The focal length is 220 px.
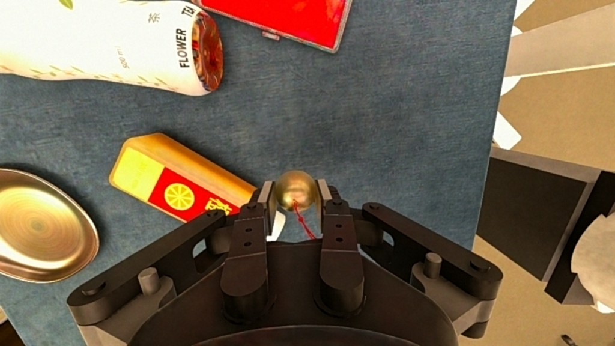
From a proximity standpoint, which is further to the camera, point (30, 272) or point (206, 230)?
point (30, 272)

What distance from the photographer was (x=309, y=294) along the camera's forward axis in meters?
0.063

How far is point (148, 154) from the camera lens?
0.175 m

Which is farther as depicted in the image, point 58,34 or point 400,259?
point 58,34

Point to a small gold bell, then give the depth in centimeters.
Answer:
[296,185], 14.6 centimeters

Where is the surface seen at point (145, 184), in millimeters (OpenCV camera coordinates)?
(-134, 9, 181)

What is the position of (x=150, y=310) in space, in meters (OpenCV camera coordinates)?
(-0.048, 0.042, 0.067)

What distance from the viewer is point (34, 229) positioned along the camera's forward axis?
9.43 inches

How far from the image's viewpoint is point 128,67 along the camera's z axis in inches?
5.94

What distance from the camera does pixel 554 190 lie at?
11.11 inches

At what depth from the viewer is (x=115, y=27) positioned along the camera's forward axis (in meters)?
0.139

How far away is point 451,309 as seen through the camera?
0.213 ft

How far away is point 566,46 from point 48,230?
2.542ft

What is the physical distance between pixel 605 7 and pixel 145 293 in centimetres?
60.8

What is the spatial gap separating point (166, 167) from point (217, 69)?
0.092m

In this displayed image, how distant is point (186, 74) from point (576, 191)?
0.427 m

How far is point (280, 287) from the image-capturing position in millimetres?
66

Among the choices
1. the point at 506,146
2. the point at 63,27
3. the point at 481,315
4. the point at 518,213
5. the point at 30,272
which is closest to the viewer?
the point at 481,315
